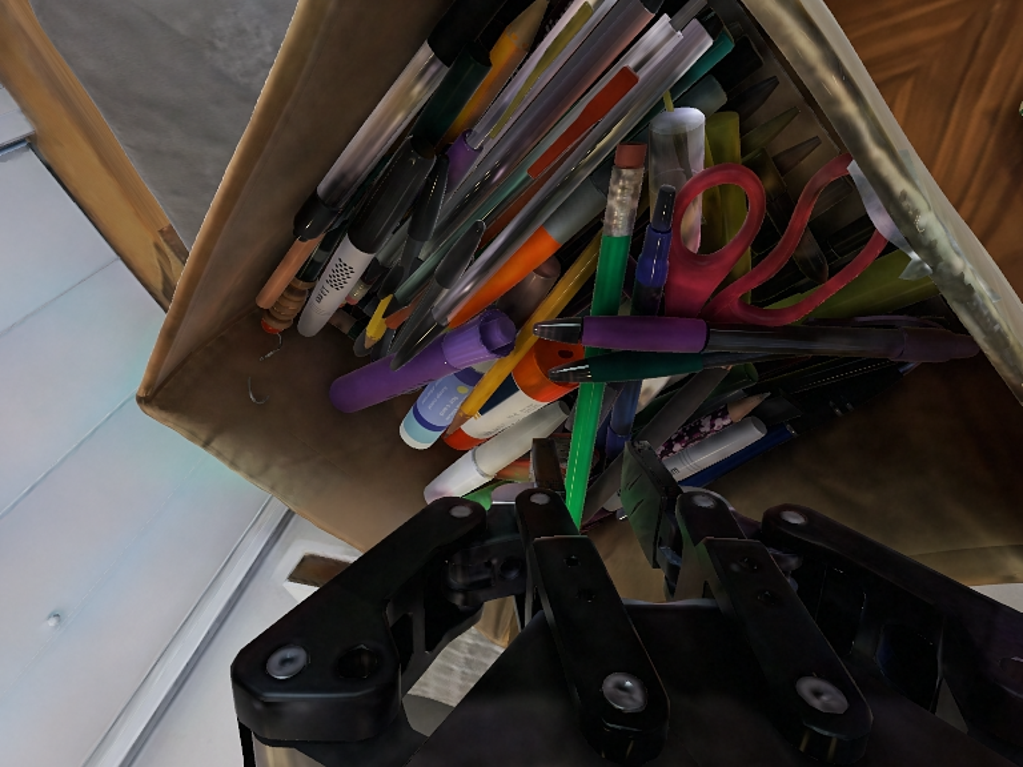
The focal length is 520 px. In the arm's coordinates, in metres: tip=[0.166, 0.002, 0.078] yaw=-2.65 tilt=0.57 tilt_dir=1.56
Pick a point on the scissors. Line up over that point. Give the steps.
Scissors: pixel (686, 293)
Going straight down, the gripper lands at: (605, 392)
Gap right in the picture ≈ 0.017 m
Gap up in the picture ≈ 0.045 m
Picture right, in the arm's axes = (cos(yaw), sin(yaw)) = (cos(-2.65), sin(-2.65)) = (-0.882, -0.472)
Picture up, in the arm's axes = (-sin(yaw), cos(yaw)) = (0.472, -0.882)
Move = gap right * picture right + gap up * picture up = 0.017 * (-0.882, -0.472) + 0.045 * (0.472, -0.882) = (0.006, -0.048) m
Goal = tip + move = (0.166, 0.002) + (0.006, -0.048) = (0.172, -0.046) m
Distance to move = sqrt(0.006^2 + (-0.048)^2) = 0.048 m
Lined up before the move (within 0.02 m)? 0.048 >= 0.02, so no
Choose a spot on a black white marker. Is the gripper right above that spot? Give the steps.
Black white marker: pixel (390, 213)
Going straight down, the gripper lands at: (605, 392)
Gap right in the picture ≈ -0.080 m
Gap up in the picture ≈ 0.055 m
Picture right, in the arm's axes = (cos(yaw), sin(yaw)) = (cos(-2.65), sin(-2.65)) = (-0.882, -0.472)
Picture up, in the arm's axes = (-sin(yaw), cos(yaw)) = (0.472, -0.882)
Move = gap right * picture right + gap up * picture up = -0.080 * (-0.882, -0.472) + 0.055 * (0.472, -0.882) = (0.097, -0.011) m
Goal = tip + move = (0.166, 0.002) + (0.097, -0.011) = (0.263, -0.009) m
Distance to move = sqrt(0.097^2 + (-0.011)^2) = 0.098 m
Lined up (within 0.02 m)? 0.098 >= 0.02, so no
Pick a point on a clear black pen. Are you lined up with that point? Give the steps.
Clear black pen: pixel (381, 127)
Going straight down, the gripper lands at: (605, 392)
Gap right in the picture ≈ -0.082 m
Gap up in the picture ≈ 0.081 m
Picture right, in the arm's axes = (cos(yaw), sin(yaw)) = (cos(-2.65), sin(-2.65)) = (-0.882, -0.472)
Picture up, in the arm's axes = (-sin(yaw), cos(yaw)) = (0.472, -0.882)
Move = gap right * picture right + gap up * picture up = -0.082 * (-0.882, -0.472) + 0.081 * (0.472, -0.882) = (0.111, -0.033) m
Goal = tip + move = (0.166, 0.002) + (0.111, -0.033) = (0.277, -0.031) m
Distance to move = sqrt(0.111^2 + (-0.033)^2) = 0.116 m
Lined up (within 0.02 m)? 0.116 >= 0.02, so no
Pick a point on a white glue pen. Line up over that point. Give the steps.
White glue pen: pixel (454, 477)
Going straight down, the gripper lands at: (605, 392)
Gap right in the picture ≈ -0.061 m
Gap up in the picture ≈ -0.075 m
Picture right, in the arm's axes = (cos(yaw), sin(yaw)) = (cos(-2.65), sin(-2.65)) = (-0.882, -0.472)
Picture up, in the arm's axes = (-sin(yaw), cos(yaw)) = (0.472, -0.882)
Move = gap right * picture right + gap up * picture up = -0.061 * (-0.882, -0.472) + (-0.075) * (0.472, -0.882) = (0.018, 0.095) m
Goal = tip + move = (0.166, 0.002) + (0.018, 0.095) = (0.184, 0.097) m
Distance to move = sqrt(0.018^2 + 0.095^2) = 0.097 m
Lined up before the move (within 0.02 m)? 0.097 >= 0.02, so no
